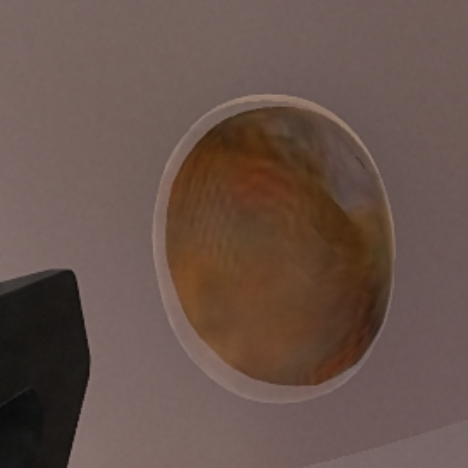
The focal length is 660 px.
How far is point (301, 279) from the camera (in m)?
0.081
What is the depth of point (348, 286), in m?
0.084
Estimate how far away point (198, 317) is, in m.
0.086
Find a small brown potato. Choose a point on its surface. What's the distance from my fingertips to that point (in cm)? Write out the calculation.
Where the fingertips would meet: pixel (295, 317), depth ~ 7.9 cm
Small brown potato: pixel (252, 253), depth ~ 8.0 cm
Forward = object depth - fingertip depth = 8.0 - 7.9 = 0.1 cm
Right of the fingertips ~ -0.5 cm
Down from the fingertips ~ -0.8 cm
Total distance = sqrt(forward**2 + right**2 + down**2) = sqrt(0.1**2 + (-0.5)**2 + (-0.8)**2) = 0.9 cm
